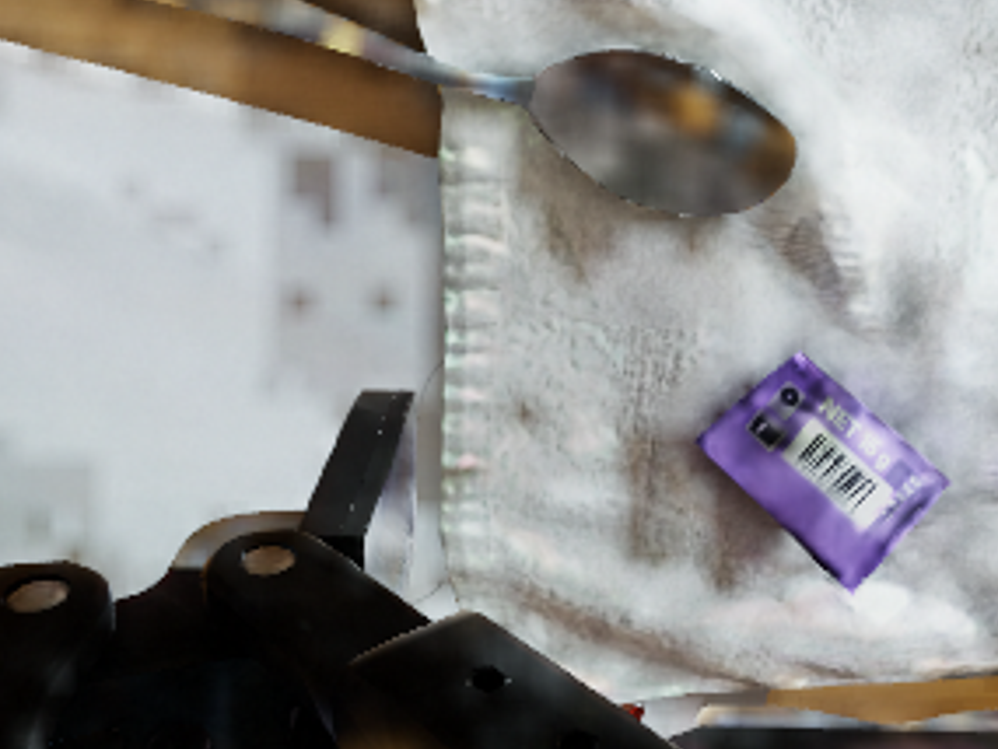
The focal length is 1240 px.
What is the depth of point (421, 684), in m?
0.085
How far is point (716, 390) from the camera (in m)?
0.356
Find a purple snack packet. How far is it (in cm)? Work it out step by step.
Pixel: (824, 481)
Edges: (772, 517), (874, 413)
Size in the image = sqrt((874 - 772)^2 + (517 - 413)^2) = 146 px
Physical size ≈ 4.2 cm
Distance = focal length * physical size / size in the image = 1240 * 4.2 / 146 = 35.7 cm
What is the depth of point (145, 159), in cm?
31.8
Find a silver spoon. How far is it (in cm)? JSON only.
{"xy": [653, 99], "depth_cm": 31.9}
